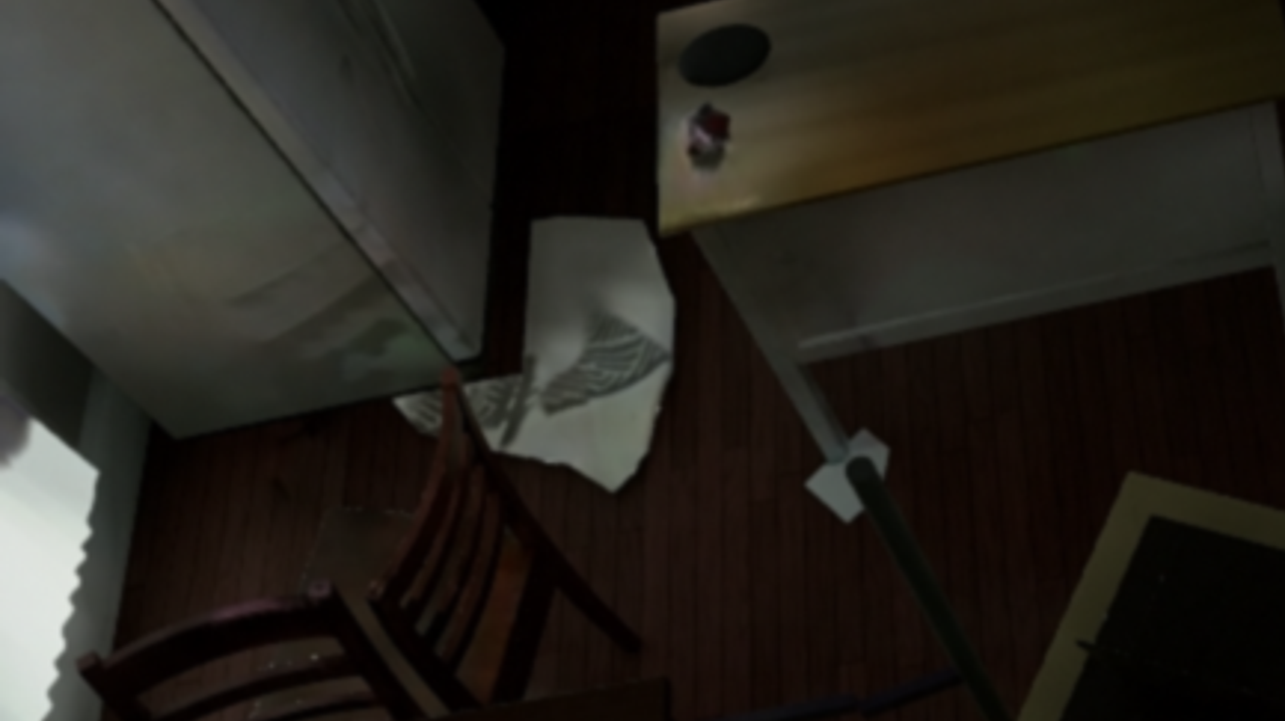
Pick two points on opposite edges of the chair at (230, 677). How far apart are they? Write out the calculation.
Physical size ≈ 42.8 cm
Endpoints: (105, 703), (376, 648)
Apparent size = √((376 − 105)² + (703 − 648)²) = 277 px
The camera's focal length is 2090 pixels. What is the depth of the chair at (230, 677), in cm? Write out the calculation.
Distance from the camera = focal length × physical size / apparent size = 2090 × 42.8 / 277 = 322.9 cm
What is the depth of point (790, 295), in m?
3.697
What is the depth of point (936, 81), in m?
3.458
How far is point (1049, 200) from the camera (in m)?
3.535
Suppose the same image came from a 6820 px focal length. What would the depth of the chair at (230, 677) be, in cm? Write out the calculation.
Distance from the camera = focal length × physical size / apparent size = 6820 × 42.8 / 277 = 1053.8 cm
